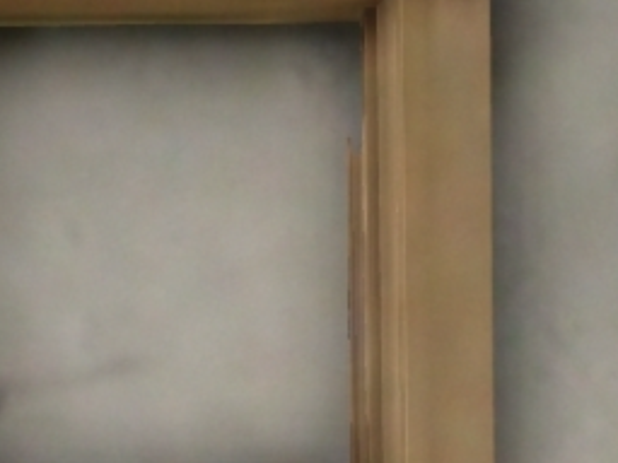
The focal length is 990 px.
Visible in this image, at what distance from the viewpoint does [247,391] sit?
115 mm

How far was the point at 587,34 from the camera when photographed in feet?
0.412

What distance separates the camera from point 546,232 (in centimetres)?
12.4

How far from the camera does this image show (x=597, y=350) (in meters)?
0.124

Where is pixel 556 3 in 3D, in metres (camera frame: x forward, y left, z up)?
(0.125, -0.027, 0.025)

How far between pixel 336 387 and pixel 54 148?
0.043m

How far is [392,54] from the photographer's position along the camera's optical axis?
0.110m

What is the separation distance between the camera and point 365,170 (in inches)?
4.48

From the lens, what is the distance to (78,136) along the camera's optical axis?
113mm

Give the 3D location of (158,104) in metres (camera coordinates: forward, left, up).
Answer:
(0.115, 0.017, 0.014)

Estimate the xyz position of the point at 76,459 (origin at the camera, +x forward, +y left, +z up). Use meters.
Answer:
(0.110, 0.027, -0.026)

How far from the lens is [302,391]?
0.116 meters

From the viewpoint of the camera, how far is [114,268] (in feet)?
0.370

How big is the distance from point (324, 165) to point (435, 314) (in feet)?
0.079
